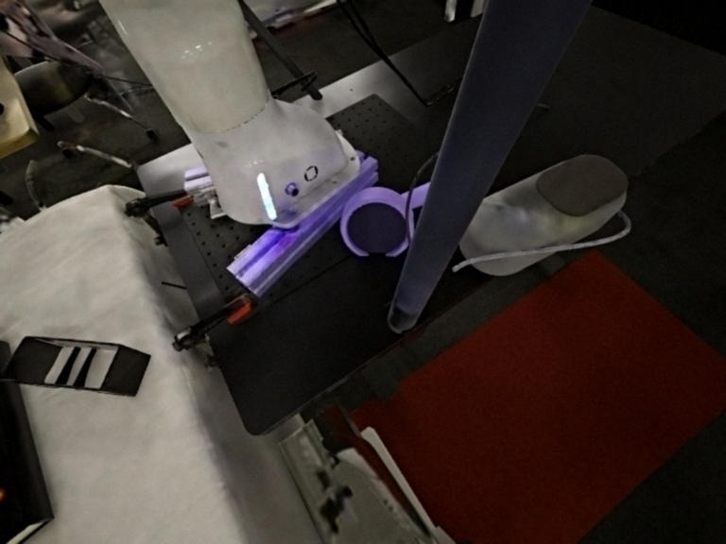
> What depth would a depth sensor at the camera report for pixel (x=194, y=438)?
40.2 centimetres
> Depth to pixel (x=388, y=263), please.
47.5 centimetres
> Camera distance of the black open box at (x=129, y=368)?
42.1 centimetres
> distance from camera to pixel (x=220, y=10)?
27.3 centimetres
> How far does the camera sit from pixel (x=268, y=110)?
35.5 centimetres
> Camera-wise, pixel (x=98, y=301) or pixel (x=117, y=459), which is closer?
pixel (x=117, y=459)
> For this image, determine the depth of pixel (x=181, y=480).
38.0 centimetres
